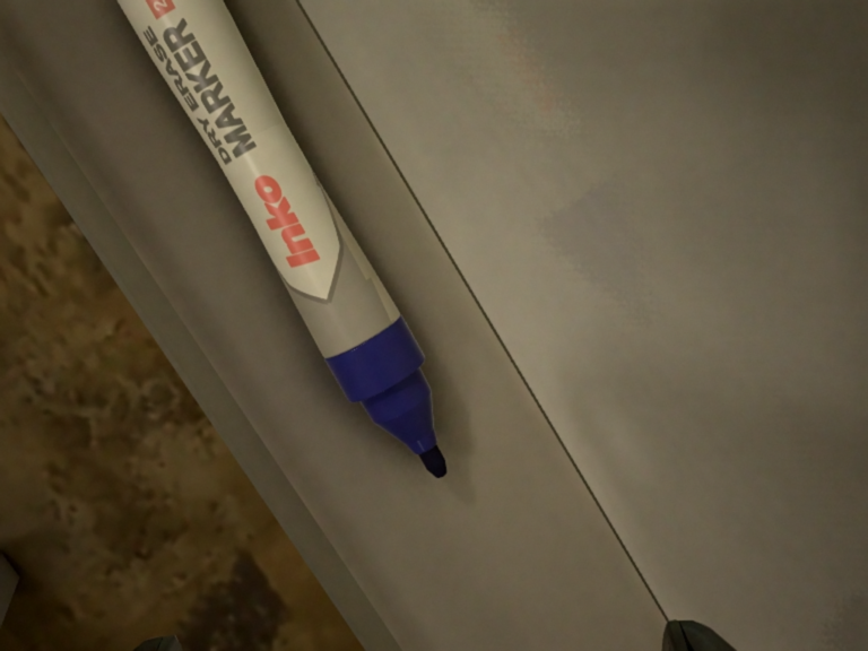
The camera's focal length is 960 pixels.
> Sideways, where's the marker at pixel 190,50 compared to the fingertips?
[A] right 4.0 centimetres
[B] left 4.0 centimetres
[B]
> Quick one: lateral offset from the jaws to point 148,17?
[A] left 4.7 centimetres
[B] right 4.7 centimetres
[A]
> how far r the fingers from point 415,364
[A] 9.2 centimetres
[B] 4.3 centimetres
[A]
> how far ahead along the gripper direction is the marker
[A] 5.6 centimetres
[B] 10.3 centimetres
[B]
> From the tips of the fingers, how far is it to point 388,384?
[A] 15.6 centimetres
[B] 8.9 centimetres
[C] 27.4 centimetres
[D] 48.1 centimetres
[B]
